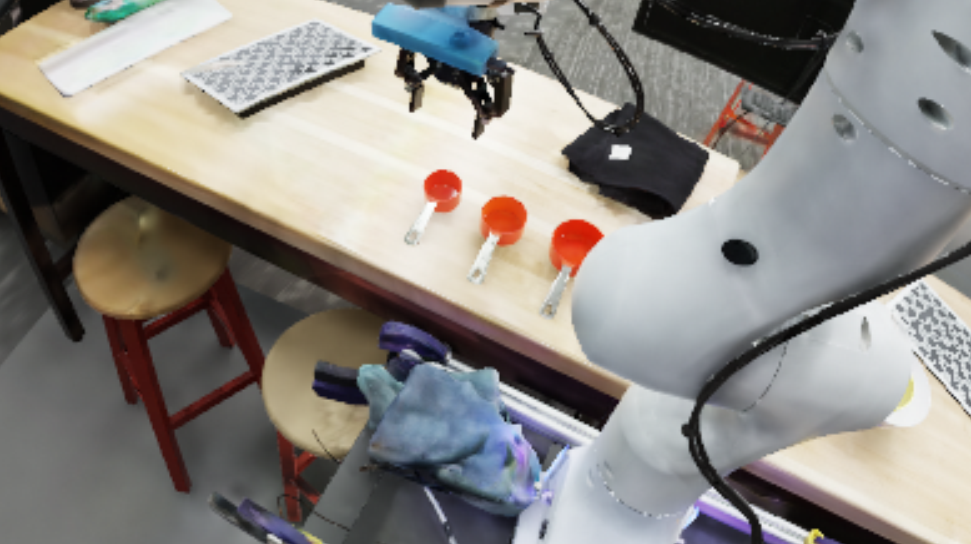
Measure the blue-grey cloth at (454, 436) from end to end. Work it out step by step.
True size ≈ 18.8 cm
Endpoints: (366, 424), (531, 447)
Size in the image = √((531 − 366)² + (447 − 424)²) = 167 px
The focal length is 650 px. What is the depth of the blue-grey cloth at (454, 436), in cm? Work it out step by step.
Depth = focal length × true size ÷ size in the image = 650 × 18.8 ÷ 167 = 73.2 cm
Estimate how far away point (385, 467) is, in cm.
67.9
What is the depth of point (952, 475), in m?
0.816
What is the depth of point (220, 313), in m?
1.502
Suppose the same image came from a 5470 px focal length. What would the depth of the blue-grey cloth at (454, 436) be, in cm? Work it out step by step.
Depth = focal length × true size ÷ size in the image = 5470 × 18.8 ÷ 167 = 615.8 cm
